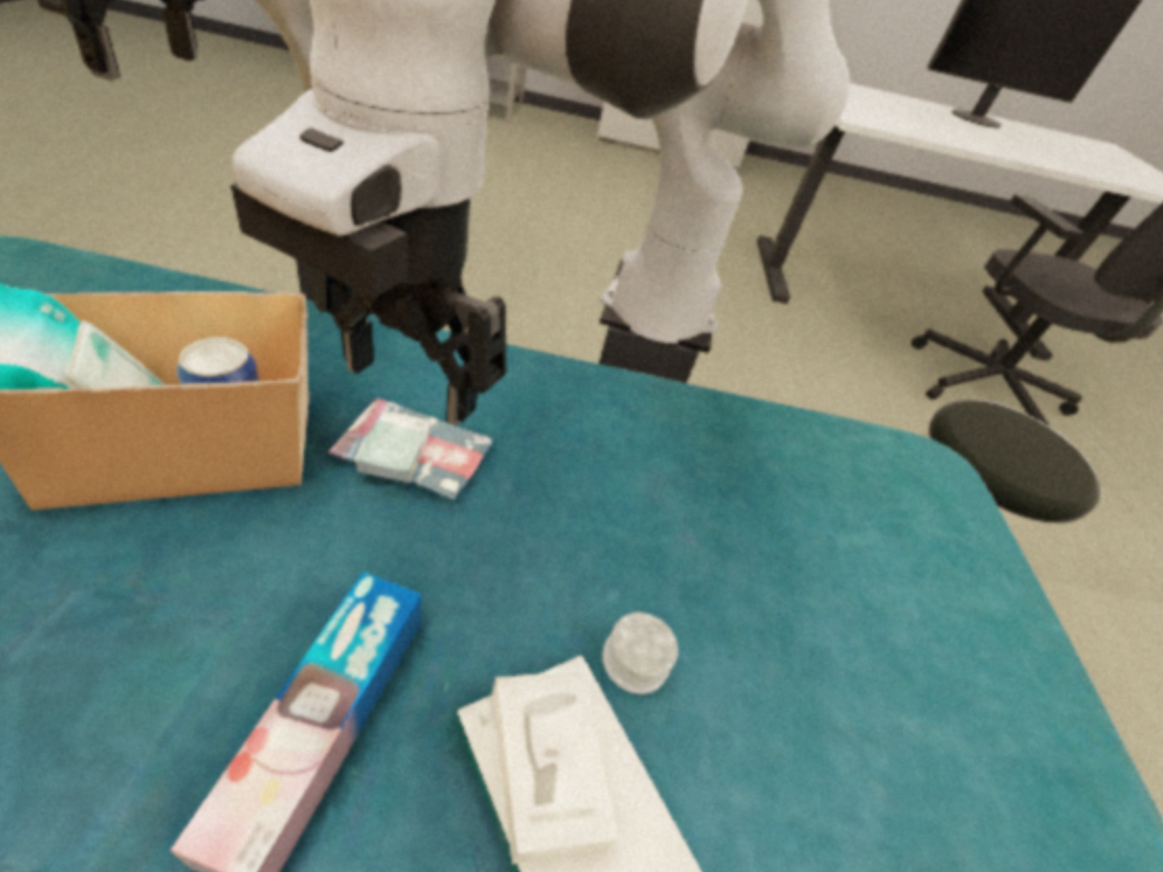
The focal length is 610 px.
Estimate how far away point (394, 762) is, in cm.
44.4
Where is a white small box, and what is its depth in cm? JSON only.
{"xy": [560, 796], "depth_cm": 39.7}
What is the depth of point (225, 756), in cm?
42.9
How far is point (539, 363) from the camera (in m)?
0.816
